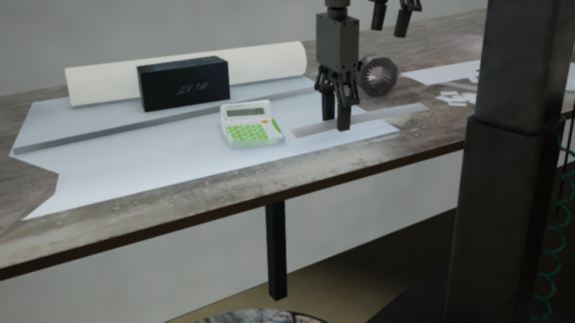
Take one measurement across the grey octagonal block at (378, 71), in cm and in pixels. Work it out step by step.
Real size: about 9.8 cm
Opposite edges: (362, 90), (389, 59)
Apparent size = sqrt((389 - 362)^2 + (90 - 59)^2) = 41 px
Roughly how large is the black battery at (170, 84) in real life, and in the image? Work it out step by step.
Real size: about 21.2 cm
Opposite edges: (139, 89), (228, 77)
Apparent size = sqrt((228 - 139)^2 + (89 - 77)^2) = 90 px
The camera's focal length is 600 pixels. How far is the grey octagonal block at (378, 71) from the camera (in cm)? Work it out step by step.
Depth = focal length * real size / apparent size = 600 * 9.8 / 41 = 143.4 cm
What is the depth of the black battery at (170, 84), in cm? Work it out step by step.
Depth = focal length * real size / apparent size = 600 * 21.2 / 90 = 141.3 cm
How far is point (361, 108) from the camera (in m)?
1.394
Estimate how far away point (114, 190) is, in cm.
105.8
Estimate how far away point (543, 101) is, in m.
1.038
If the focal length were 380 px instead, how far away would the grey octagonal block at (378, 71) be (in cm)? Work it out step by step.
Depth = focal length * real size / apparent size = 380 * 9.8 / 41 = 90.8 cm
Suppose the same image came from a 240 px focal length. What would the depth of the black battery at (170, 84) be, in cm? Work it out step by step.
Depth = focal length * real size / apparent size = 240 * 21.2 / 90 = 56.5 cm
